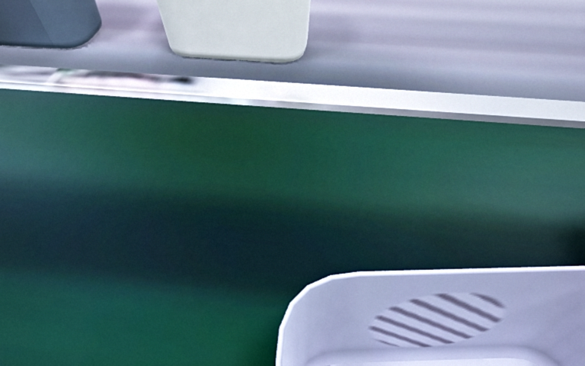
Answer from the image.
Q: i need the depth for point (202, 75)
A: roughly 515 mm
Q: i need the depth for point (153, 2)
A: roughly 658 mm
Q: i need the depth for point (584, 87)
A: roughly 501 mm
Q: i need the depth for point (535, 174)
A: roughly 400 mm
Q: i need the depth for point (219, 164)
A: roughly 409 mm
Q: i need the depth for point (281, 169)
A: roughly 404 mm
